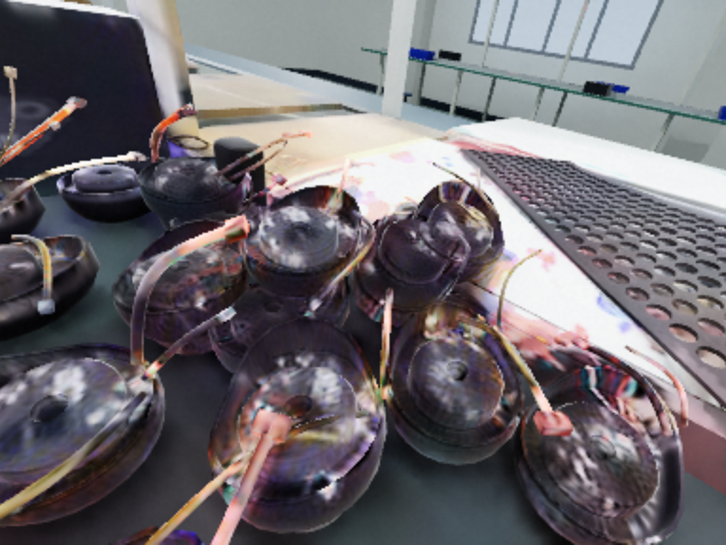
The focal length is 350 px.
The distance from the camera to the motors at x=318, y=390 is 14.3 cm.
A string stretched from the motors at x=318, y=390 to the spot at x=528, y=398 would measure 14.1 cm.
From where the picture was taken, the spot at x=373, y=458 is about 12.6 cm away.
Measured in 3D, the distance from the spot at x=184, y=424 to the spot at x=93, y=21 is 35.4 cm.
The spot at x=61, y=511 appears at a camera distance of 13.5 cm.
